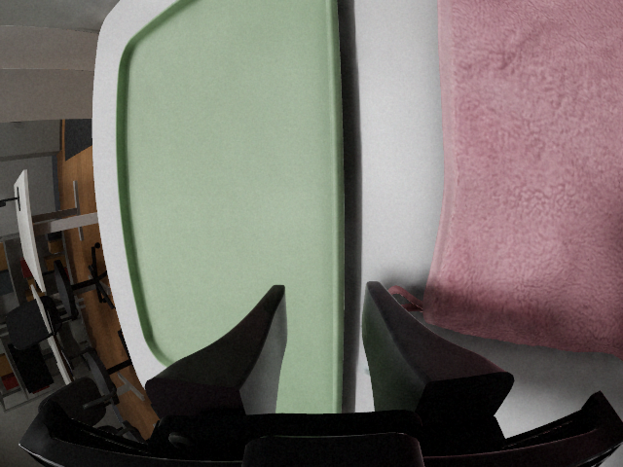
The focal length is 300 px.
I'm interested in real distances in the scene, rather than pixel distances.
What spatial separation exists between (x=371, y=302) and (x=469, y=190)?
63 mm

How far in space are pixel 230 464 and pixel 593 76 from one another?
0.558 feet

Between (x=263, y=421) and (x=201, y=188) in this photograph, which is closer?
(x=263, y=421)

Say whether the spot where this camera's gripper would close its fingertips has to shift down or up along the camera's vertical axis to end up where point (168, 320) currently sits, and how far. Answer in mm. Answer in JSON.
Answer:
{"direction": "down", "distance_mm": 65}

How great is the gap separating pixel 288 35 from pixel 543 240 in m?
0.174

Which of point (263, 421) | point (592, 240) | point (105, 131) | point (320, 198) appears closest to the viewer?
point (263, 421)

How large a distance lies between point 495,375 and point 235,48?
0.222m

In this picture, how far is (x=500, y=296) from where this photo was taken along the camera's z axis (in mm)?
113

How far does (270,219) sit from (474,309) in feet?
0.419

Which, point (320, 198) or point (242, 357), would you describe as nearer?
point (242, 357)

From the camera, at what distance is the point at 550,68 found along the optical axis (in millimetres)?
84

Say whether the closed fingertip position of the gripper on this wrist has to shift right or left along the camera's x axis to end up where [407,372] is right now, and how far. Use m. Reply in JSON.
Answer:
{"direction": "right", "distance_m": 0.016}

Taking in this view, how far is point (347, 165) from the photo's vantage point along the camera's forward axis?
0.156m

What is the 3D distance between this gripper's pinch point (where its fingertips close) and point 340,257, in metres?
0.035

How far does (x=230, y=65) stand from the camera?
0.594 feet

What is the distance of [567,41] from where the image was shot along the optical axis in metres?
0.076

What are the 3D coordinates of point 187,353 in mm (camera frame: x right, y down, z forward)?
(-131, 127, 282)

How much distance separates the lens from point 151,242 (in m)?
0.274

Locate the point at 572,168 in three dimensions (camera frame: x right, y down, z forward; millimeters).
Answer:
(106, -26, 88)

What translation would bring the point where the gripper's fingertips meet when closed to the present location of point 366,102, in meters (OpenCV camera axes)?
(0.023, -0.095, 0.020)

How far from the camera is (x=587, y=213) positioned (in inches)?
3.43

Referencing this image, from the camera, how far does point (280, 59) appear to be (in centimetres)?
16.0

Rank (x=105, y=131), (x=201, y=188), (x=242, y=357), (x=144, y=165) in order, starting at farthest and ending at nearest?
(x=105, y=131), (x=144, y=165), (x=201, y=188), (x=242, y=357)

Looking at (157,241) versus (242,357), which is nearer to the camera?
(242,357)

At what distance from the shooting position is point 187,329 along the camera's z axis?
26.9 centimetres

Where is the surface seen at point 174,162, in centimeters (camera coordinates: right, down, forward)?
(-11.5, -5.9, 23.0)

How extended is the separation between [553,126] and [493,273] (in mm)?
70
